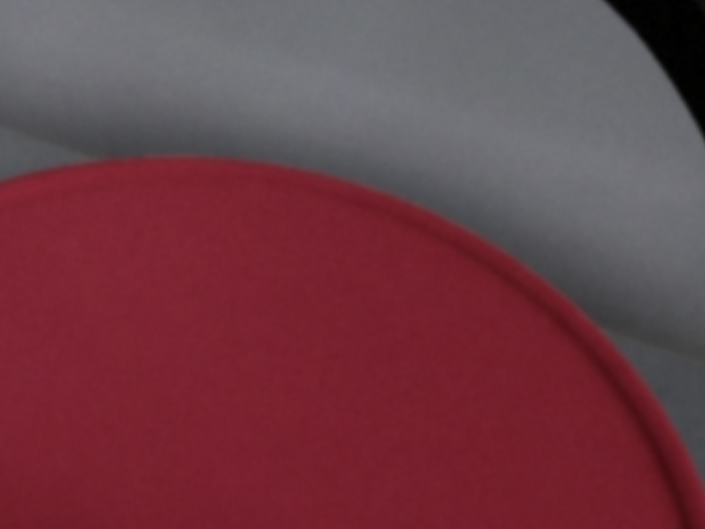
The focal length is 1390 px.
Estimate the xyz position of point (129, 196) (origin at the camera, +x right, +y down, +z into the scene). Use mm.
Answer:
(-23, -7, 142)

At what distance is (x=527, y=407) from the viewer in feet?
0.420

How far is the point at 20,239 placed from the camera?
137 mm

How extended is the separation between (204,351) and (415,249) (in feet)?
0.082

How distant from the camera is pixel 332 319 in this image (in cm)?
13.3

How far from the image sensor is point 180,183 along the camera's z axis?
14.4 cm

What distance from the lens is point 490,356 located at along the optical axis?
132 millimetres

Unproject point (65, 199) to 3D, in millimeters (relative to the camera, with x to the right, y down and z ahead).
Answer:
(-30, -7, 141)

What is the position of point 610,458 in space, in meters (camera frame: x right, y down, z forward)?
(0.022, 0.017, 0.125)

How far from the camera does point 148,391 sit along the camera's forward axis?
0.410ft

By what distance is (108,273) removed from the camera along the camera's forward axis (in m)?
0.134

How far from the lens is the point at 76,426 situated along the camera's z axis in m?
0.122

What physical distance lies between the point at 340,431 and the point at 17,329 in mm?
32

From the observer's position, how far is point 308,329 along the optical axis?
0.433 ft
